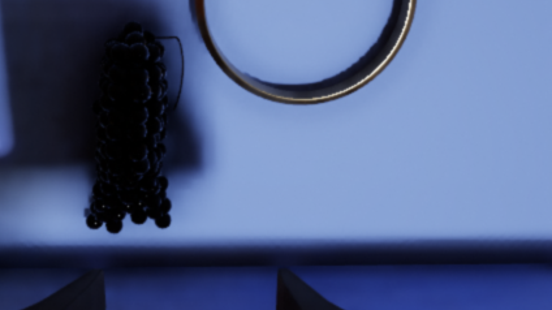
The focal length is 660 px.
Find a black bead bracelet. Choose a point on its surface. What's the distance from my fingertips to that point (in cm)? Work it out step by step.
Where the fingertips would meet: pixel (190, 289), depth ≈ 17.4 cm
Black bead bracelet: pixel (117, 194), depth ≈ 21.5 cm
Ahead = object depth - fingertip depth = 21.5 - 17.4 = 4.1 cm
Right of the fingertips ≈ -2.6 cm
Down from the fingertips ≈ -2.0 cm
Total distance = √(ahead² + right² + down²) = √(4.1² + (-2.6)² + (-2.0)²) = 5.3 cm
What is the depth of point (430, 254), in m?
0.232
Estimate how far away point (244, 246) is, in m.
0.230
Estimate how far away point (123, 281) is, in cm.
22.4
